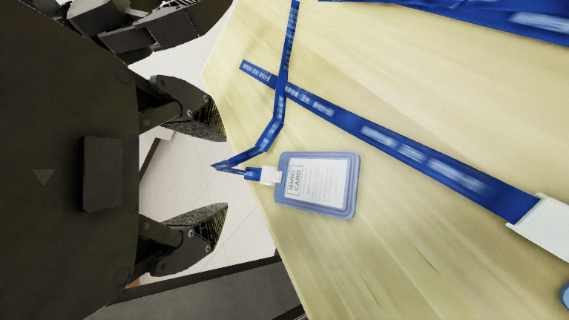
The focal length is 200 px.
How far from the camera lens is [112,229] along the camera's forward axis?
0.210 ft

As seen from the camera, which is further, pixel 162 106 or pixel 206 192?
pixel 206 192

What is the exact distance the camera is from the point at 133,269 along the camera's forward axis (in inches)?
2.77

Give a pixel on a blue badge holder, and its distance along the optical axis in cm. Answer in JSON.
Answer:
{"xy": [331, 181], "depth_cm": 21.5}

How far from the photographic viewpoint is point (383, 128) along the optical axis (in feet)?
0.622

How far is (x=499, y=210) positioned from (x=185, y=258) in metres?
0.198

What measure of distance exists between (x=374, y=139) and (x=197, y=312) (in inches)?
15.34

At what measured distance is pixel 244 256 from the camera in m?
1.398

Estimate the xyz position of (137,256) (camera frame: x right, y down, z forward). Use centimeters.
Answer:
(-7.0, 4.6, 9.8)

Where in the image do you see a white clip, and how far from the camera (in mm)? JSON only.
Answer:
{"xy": [538, 228], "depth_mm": 116}

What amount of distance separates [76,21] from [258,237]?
131.3cm

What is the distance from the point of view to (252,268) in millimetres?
472

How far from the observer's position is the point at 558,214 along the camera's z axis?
0.113 meters

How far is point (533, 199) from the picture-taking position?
0.122 m

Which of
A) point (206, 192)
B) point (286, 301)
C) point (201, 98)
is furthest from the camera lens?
point (206, 192)

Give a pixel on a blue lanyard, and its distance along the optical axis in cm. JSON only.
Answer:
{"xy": [423, 157], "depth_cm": 16.4}

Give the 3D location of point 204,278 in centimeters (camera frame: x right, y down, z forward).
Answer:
(-15.3, 22.8, 39.0)

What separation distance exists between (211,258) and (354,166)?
1.803 meters

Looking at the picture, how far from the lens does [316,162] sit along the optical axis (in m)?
0.232

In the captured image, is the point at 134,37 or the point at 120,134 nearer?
the point at 120,134
